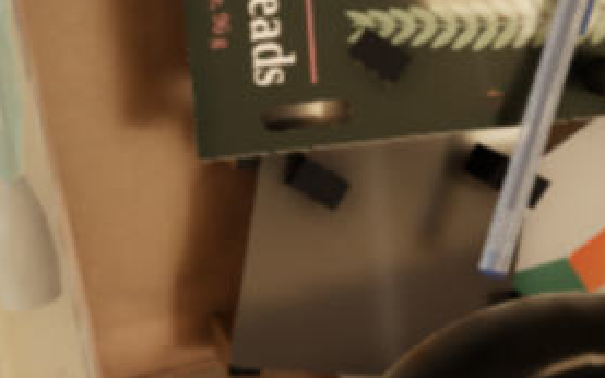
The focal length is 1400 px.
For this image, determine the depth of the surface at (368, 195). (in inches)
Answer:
~19.5 inches
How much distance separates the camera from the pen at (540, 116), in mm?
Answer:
~463 millimetres
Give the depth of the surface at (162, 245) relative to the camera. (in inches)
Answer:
~20.8 inches
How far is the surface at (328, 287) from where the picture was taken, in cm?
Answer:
~49.7 centimetres
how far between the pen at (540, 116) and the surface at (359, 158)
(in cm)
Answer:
~6.7 centimetres
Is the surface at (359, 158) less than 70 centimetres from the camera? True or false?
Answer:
true
